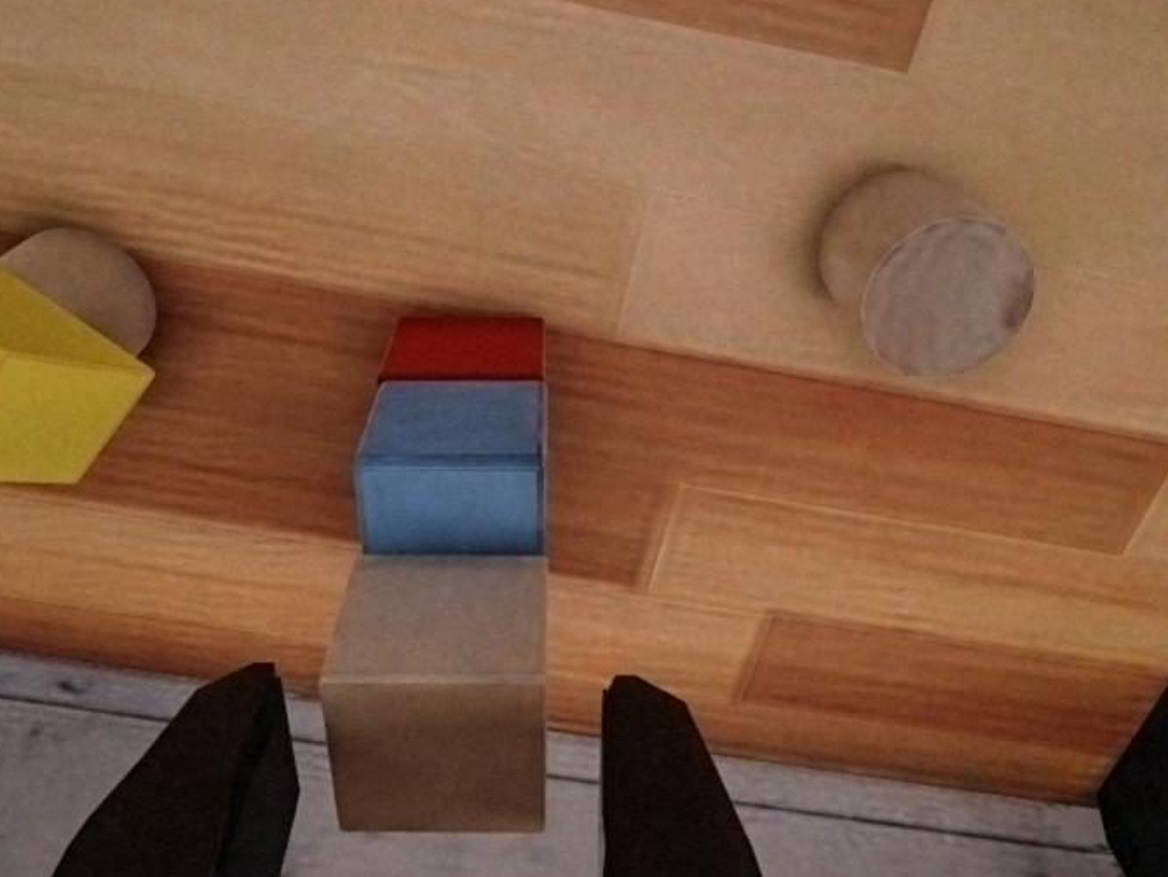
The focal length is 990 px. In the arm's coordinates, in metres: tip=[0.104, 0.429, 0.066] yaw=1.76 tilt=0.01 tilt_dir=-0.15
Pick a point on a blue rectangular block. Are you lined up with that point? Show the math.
Blue rectangular block: pixel (443, 443)
Where the gripper would land: (459, 625)
Error right in the image ≈ -0.001 m
Error up in the image ≈ 0.030 m
Image right, in the arm's axes = (cos(yaw), sin(yaw)) = (cos(1.76), sin(1.76)) = (-0.188, 0.982)
Image up, in the arm's axes = (-sin(yaw), cos(yaw)) = (-0.982, -0.188)
Move = error right × image right + error up × image up = -0.001 × (-0.188, 0.982) + 0.030 × (-0.982, -0.188) = (-0.029, -0.007) m
Target = tip + move = (0.104, 0.429) + (-0.029, -0.007) = (0.075, 0.422) m
Length of the move = √((-0.029)² + (-0.007)²) = 0.030 m
Lined up (within 0.02 m)? 0.030 ≥ 0.02, so no
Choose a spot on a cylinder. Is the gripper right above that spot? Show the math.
Cylinder: pixel (886, 267)
Where the gripper would land: (459, 625)
Error right in the image ≈ 0.070 m
Error up in the image ≈ 0.050 m
Image right, in the arm's axes = (cos(yaw), sin(yaw)) = (cos(1.76), sin(1.76)) = (-0.188, 0.982)
Image up, in the arm's axes = (-sin(yaw), cos(yaw)) = (-0.982, -0.188)
Move = error right × image right + error up × image up = 0.070 × (-0.188, 0.982) + 0.050 × (-0.982, -0.188) = (-0.062, 0.059) m
Target = tip + move = (0.104, 0.429) + (-0.062, 0.059) = (0.042, 0.488) m
Length of the move = √((-0.062)² + 0.059²) = 0.086 m
Lined up (within 0.02 m)? 0.086 ≥ 0.02, so no
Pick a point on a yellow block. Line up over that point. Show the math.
Yellow block: pixel (7, 412)
Where the gripper would land: (459, 625)
Error right in the image ≈ -0.071 m
Error up in the image ≈ 0.031 m
Image right, in the arm's axes = (cos(yaw), sin(yaw)) = (cos(1.76), sin(1.76)) = (-0.188, 0.982)
Image up, in the arm's axes = (-sin(yaw), cos(yaw)) = (-0.982, -0.188)
Move = error right × image right + error up × image up = -0.071 × (-0.188, 0.982) + 0.031 × (-0.982, -0.188) = (-0.017, -0.076) m
Target = tip + move = (0.104, 0.429) + (-0.017, -0.076) = (0.087, 0.353) m
Length of the move = √((-0.017)² + (-0.076)²) = 0.078 m
Lined up before the move (within 0.02 m)? 0.078 ≥ 0.02, so no
